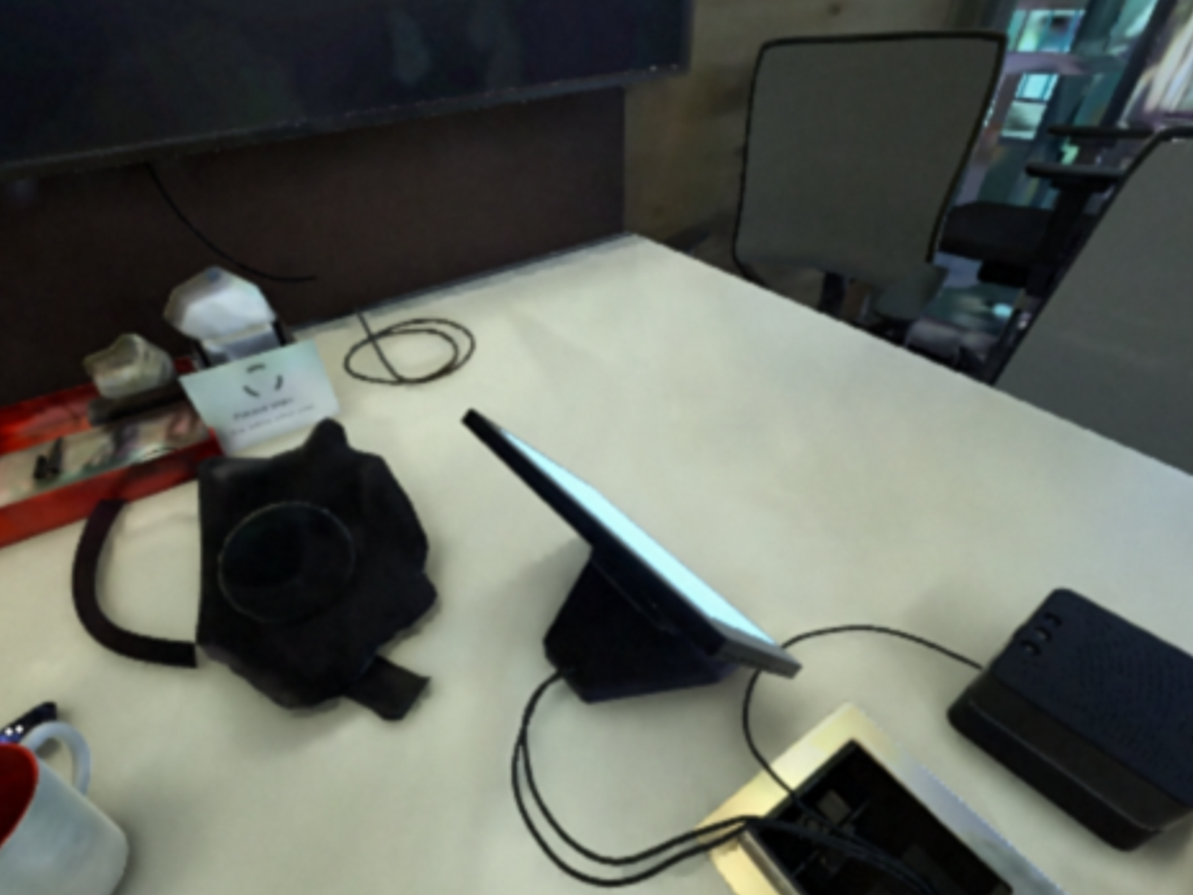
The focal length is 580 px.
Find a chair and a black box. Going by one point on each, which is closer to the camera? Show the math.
Chair: at (862, 142), depth ≈ 124.3 cm
Black box: at (1109, 726), depth ≈ 35.5 cm
Depths: 35.5 < 124.3
Closer to the camera: black box
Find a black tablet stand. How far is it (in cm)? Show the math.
Position in the image: (631, 623)
Edges: (543, 647), (642, 530)
Span in the image = √((642 − 543)² + (647 − 530)²) = 153 px
Physical span ≈ 12.7 cm
Distance from the camera = focal length × physical span ÷ span in the image = 580 × 12.7 ÷ 153 = 48.1 cm
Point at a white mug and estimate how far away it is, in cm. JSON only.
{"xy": [32, 844], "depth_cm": 31.2}
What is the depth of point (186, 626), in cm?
52.8
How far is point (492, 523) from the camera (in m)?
0.610
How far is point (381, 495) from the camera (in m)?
0.571
